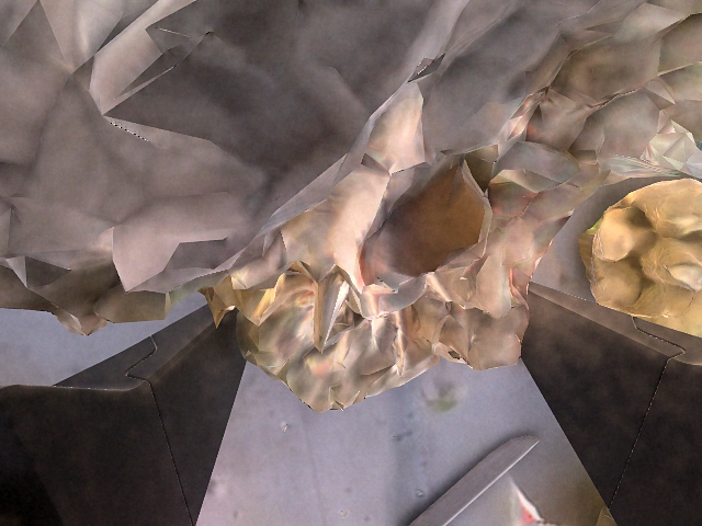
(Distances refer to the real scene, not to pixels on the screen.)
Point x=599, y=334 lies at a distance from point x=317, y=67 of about 0.074m.
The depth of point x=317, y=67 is 0.031m.
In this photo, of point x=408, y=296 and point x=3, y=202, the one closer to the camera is point x=3, y=202.
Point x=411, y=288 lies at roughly 0.081m from the camera.
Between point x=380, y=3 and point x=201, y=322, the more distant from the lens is point x=201, y=322.
